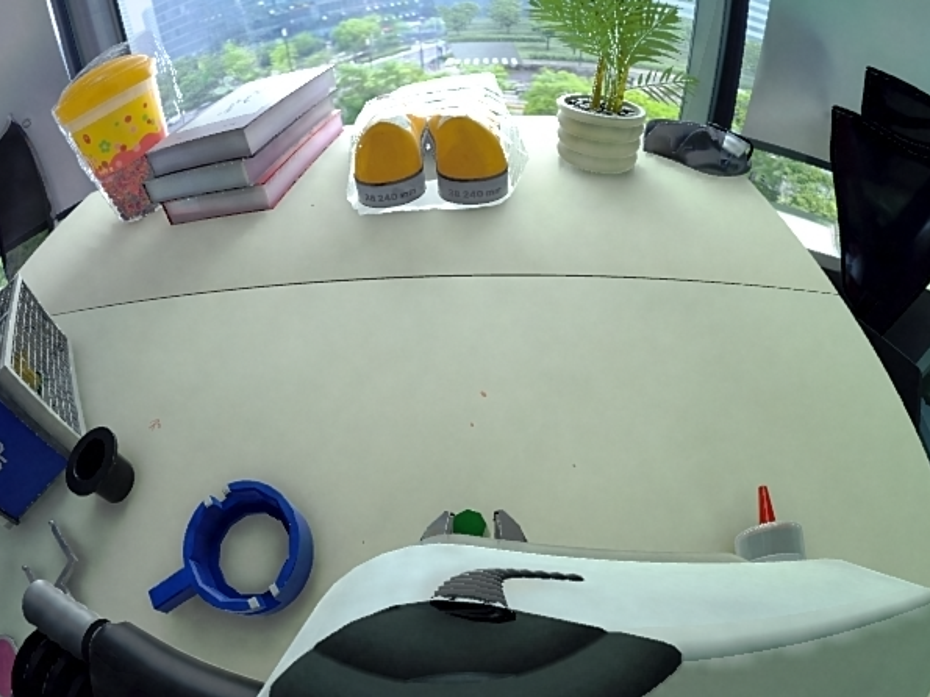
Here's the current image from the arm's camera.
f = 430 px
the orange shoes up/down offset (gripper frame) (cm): 15.8 up
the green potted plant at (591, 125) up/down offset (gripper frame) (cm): 17.9 up
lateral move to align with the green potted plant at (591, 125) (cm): 12.5 right
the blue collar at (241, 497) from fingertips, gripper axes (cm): 12.7 left, 4.2 down and 5.0 forward
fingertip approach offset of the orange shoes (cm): 27.7
